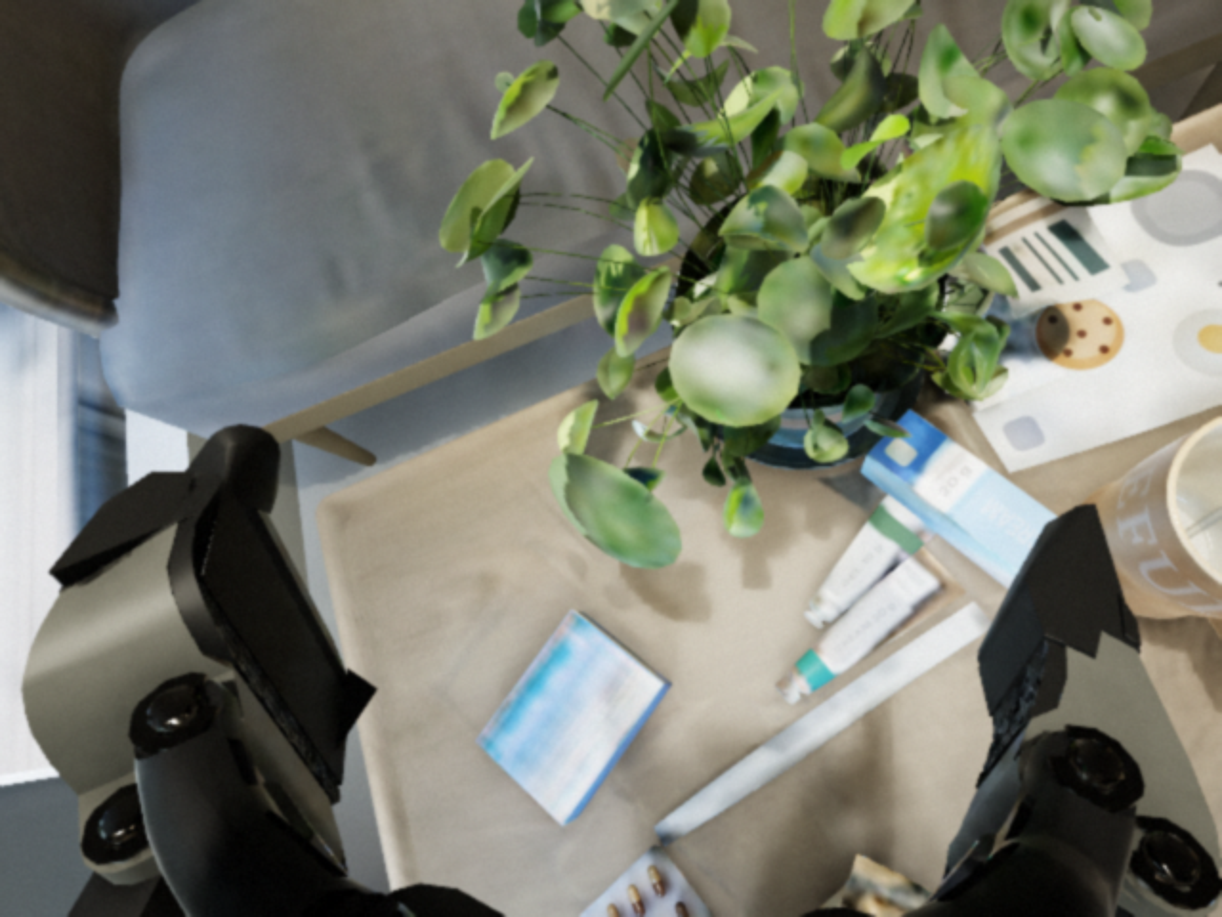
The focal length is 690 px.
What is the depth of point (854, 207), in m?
0.196
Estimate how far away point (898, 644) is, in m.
0.424
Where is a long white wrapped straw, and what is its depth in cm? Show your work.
Pixel: (921, 650)
Edge pixels: (658, 836), (982, 612)
Apparent size = sqrt((982 - 658)**2 + (836 - 612)**2) = 394 px
True size ~ 23.8 cm
Depth = focal length * true size / apparent size = 690 * 23.8 / 394 = 41.7 cm
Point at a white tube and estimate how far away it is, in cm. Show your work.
Pixel: (894, 547)
Edge pixels: (825, 620), (912, 512)
Apparent size = sqrt((912 - 825)**2 + (620 - 512)**2) = 139 px
True size ~ 9.0 cm
Depth = focal length * true size / apparent size = 690 * 9.0 / 139 = 44.7 cm
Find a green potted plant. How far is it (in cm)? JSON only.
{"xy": [758, 362], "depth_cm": 24.2}
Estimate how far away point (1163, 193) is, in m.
0.456
